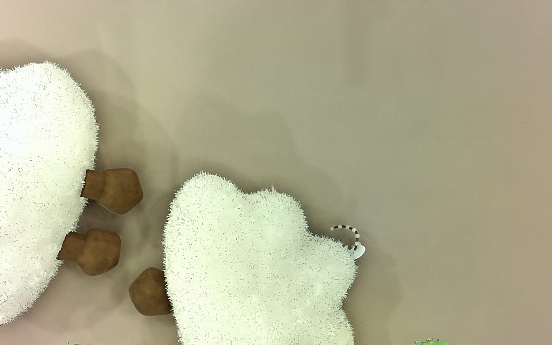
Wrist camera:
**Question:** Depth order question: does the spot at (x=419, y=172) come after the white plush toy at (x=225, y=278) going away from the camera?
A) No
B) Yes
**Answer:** B) Yes

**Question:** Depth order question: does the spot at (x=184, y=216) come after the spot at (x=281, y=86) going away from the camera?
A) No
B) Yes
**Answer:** A) No

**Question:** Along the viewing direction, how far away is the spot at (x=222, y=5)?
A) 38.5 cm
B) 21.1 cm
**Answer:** B) 21.1 cm

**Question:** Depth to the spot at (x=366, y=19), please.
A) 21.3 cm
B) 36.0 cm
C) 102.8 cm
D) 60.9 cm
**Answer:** A) 21.3 cm

